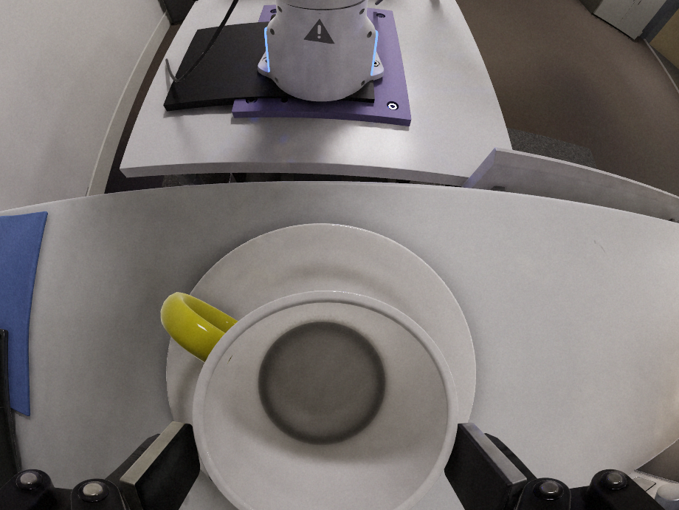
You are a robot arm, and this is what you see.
From the fingertips, the nearer of the white mug at <279, 380> and the blue cloth at <5, 268> is the white mug.
From the fingertips, the nearer of pixel <54, 233> and pixel <96, 413> is pixel <96, 413>.
